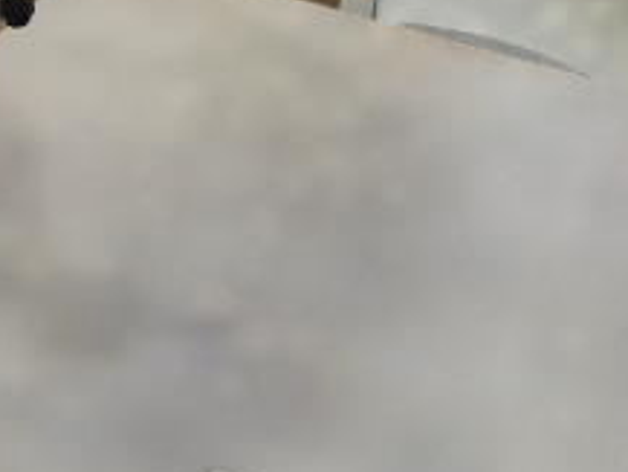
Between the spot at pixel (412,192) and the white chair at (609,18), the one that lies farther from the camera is the white chair at (609,18).
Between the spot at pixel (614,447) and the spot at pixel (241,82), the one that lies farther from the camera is the spot at pixel (241,82).
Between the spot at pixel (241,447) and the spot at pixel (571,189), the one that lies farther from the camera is the spot at pixel (571,189).
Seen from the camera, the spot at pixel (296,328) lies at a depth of one hundred forty-three centimetres.
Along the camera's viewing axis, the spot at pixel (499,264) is one hundred fifty-seven centimetres out.
